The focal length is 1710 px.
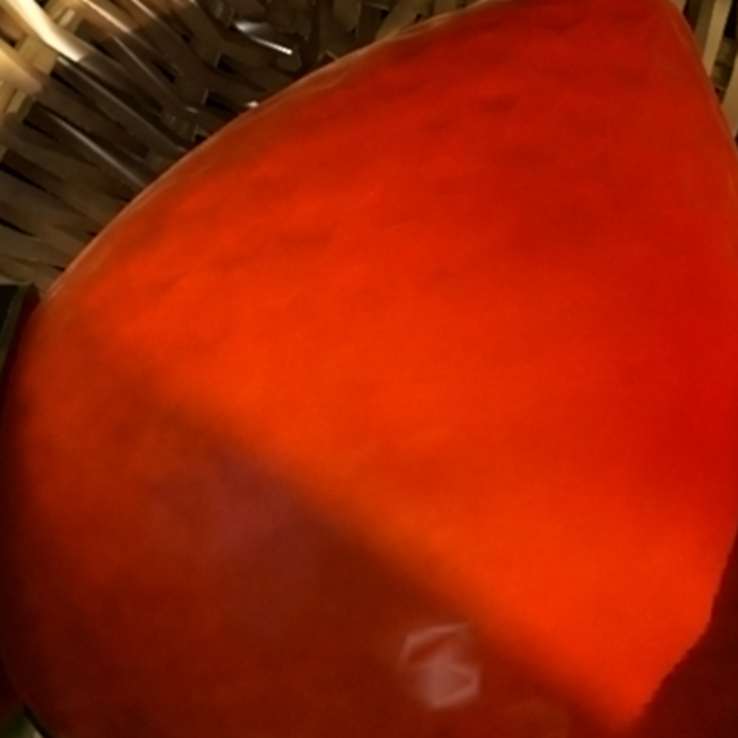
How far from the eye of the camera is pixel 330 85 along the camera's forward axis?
0.088 meters

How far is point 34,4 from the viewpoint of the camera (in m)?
0.137

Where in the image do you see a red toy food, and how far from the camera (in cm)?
(510, 381), 7.6 cm

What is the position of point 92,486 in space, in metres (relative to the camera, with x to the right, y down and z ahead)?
(-0.013, 0.005, 0.078)

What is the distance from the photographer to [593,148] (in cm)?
8.3

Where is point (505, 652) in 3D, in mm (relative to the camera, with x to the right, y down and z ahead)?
(6, 12, 74)

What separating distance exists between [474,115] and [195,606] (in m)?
0.027

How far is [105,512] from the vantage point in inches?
3.04

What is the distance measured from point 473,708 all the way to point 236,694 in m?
0.010

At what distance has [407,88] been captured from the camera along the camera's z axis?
0.085 meters

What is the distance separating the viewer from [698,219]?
0.276ft

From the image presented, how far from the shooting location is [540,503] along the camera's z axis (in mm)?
75

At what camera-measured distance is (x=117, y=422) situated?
0.078m

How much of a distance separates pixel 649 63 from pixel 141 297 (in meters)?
0.029
